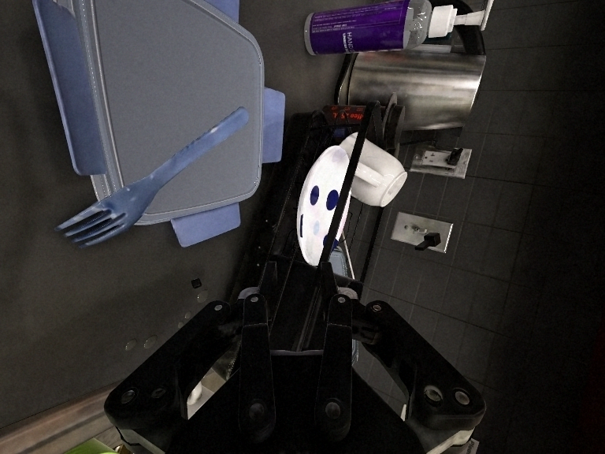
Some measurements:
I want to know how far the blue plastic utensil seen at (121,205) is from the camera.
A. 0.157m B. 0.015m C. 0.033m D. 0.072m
A.
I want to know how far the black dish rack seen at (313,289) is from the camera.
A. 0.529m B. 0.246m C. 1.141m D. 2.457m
B.
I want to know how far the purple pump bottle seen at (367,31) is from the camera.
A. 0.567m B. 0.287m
B.
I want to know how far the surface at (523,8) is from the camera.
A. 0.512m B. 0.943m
A.
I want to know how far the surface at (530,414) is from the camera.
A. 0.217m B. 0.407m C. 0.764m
B.
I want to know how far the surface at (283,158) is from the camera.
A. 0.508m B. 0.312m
B.
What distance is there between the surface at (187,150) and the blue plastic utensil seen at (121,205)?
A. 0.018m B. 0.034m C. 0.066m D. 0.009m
C.
